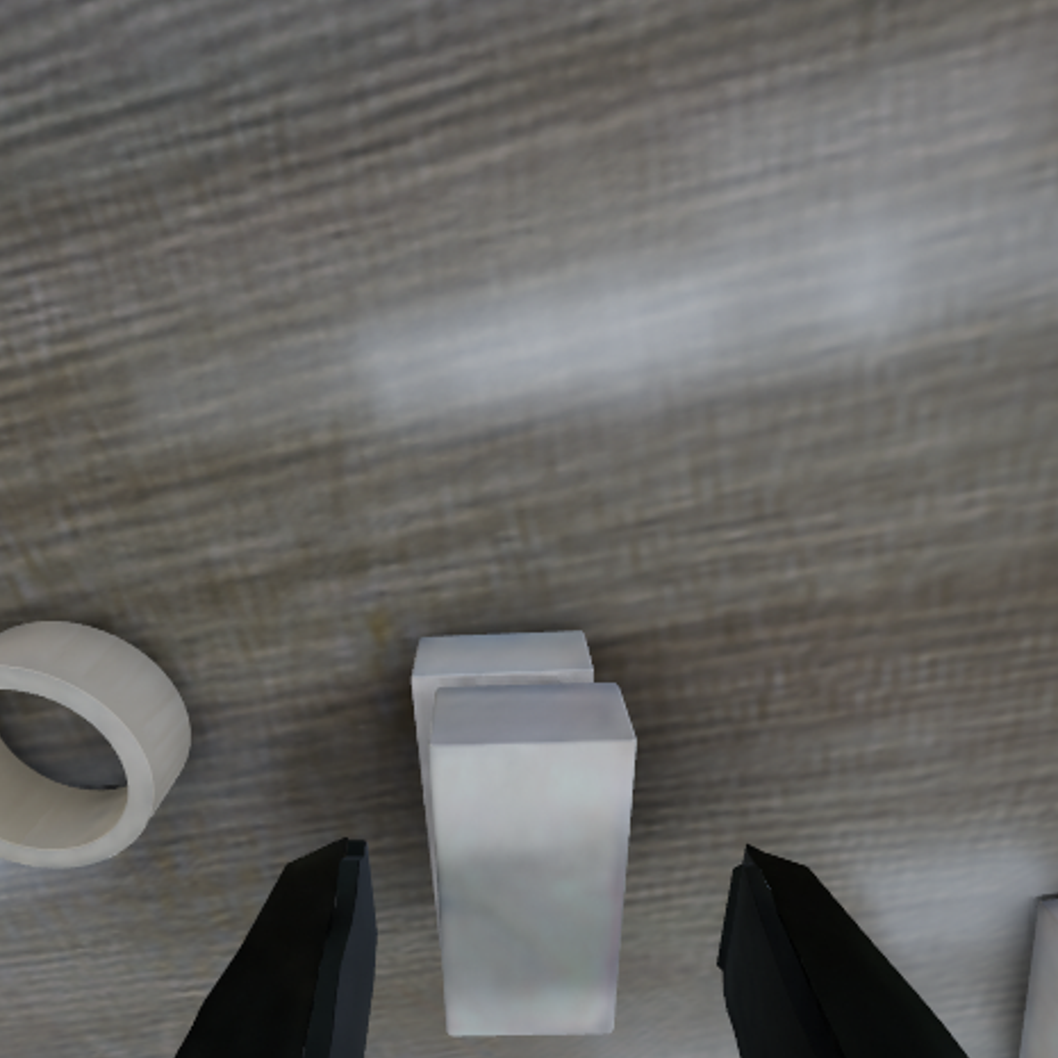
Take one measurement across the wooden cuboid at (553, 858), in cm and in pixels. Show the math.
Physical span ≈ 2.8 cm
Opposite edges: (435, 858), (627, 858)
Span in the image = 627 - 435 = 192 px
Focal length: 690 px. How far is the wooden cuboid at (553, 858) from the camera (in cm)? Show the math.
Depth = focal length × physical span / span in the image = 690 × 2.8 / 192 = 10.1 cm
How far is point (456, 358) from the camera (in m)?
0.10
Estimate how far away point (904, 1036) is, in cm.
7.4
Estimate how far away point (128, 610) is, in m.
0.12
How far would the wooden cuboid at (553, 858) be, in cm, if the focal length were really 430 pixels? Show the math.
Depth = focal length × physical span / span in the image = 430 × 2.8 / 192 = 6.3 cm
